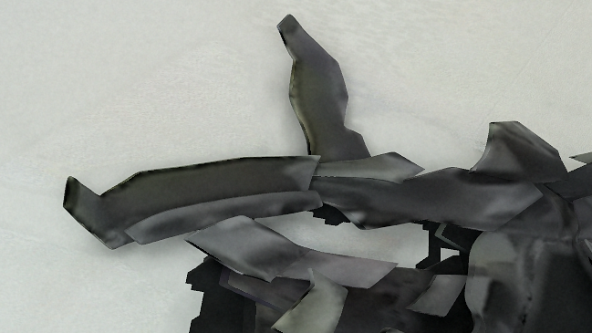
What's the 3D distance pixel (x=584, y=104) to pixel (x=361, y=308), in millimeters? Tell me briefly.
Somewhere around 336mm.
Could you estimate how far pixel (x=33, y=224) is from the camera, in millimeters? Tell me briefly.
Depth: 726mm.
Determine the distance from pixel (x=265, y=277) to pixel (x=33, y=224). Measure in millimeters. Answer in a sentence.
It comes to 192mm.
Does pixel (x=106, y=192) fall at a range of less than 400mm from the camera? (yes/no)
no
